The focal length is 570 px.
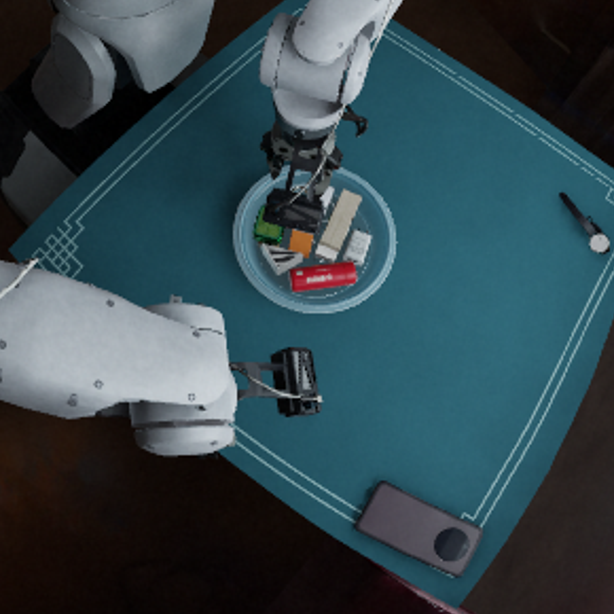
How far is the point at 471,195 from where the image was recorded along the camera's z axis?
87.3 centimetres

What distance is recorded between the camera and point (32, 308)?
321 millimetres

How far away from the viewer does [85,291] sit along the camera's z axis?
0.35 metres

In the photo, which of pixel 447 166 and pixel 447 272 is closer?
pixel 447 272

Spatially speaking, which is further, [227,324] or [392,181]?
[392,181]

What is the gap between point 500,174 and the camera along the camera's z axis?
89.1 cm

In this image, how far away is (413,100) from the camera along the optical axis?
92.3cm

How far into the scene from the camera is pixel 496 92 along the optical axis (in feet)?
3.10

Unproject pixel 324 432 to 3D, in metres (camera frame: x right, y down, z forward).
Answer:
(0.019, 0.169, 0.757)

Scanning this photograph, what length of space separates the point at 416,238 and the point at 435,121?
0.23 metres

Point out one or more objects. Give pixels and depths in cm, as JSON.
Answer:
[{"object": "phone", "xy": [449, 549], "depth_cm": 70.7}]

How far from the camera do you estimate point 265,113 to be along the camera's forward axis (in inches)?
35.17

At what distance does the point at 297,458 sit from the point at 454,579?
0.27m

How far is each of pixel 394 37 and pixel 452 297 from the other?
0.51 metres

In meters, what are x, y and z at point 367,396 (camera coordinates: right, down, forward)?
(0.078, 0.123, 0.773)

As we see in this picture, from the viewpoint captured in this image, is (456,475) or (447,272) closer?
(456,475)

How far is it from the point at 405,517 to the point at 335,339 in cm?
26.0

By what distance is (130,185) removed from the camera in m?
0.84
